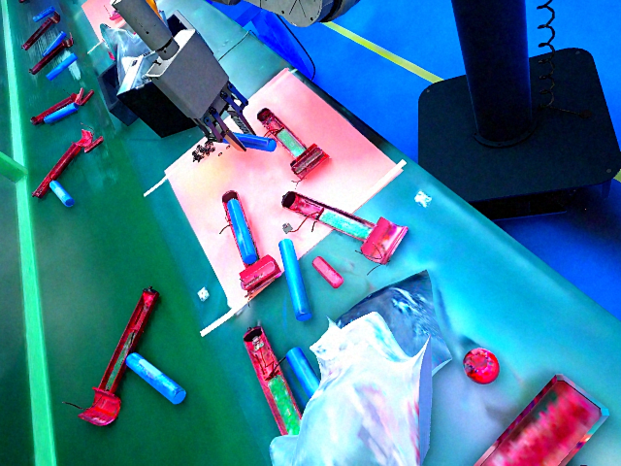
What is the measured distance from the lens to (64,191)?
1.143m

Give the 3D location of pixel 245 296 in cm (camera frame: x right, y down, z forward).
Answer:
(-10.5, 10.2, 68.4)

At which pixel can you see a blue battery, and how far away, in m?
(261,145), 0.760 m

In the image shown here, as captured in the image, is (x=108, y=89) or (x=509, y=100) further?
(x=108, y=89)

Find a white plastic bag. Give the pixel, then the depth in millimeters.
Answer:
(382, 397), 447 millimeters

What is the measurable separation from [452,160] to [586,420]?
1.008 m

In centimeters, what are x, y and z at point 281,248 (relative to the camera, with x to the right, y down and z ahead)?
(-4.7, 2.5, 69.6)

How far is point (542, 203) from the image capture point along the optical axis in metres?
1.261

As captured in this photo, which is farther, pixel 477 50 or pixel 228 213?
pixel 477 50

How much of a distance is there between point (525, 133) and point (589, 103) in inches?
7.42

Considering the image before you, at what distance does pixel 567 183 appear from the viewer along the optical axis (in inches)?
44.71

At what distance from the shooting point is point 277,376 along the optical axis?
23.77 inches

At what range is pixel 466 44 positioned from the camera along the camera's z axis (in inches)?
40.89

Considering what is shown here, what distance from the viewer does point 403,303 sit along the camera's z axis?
0.560m

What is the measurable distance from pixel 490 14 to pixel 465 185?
479mm

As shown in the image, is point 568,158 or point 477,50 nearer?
point 477,50

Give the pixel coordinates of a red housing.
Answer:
(70,153)

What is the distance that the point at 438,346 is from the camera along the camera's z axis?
52.2 centimetres

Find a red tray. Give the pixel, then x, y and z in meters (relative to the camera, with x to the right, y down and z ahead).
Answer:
(539, 436), at (0.235, 0.209, 0.437)

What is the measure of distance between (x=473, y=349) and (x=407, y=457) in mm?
147

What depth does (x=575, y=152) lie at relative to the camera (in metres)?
1.166
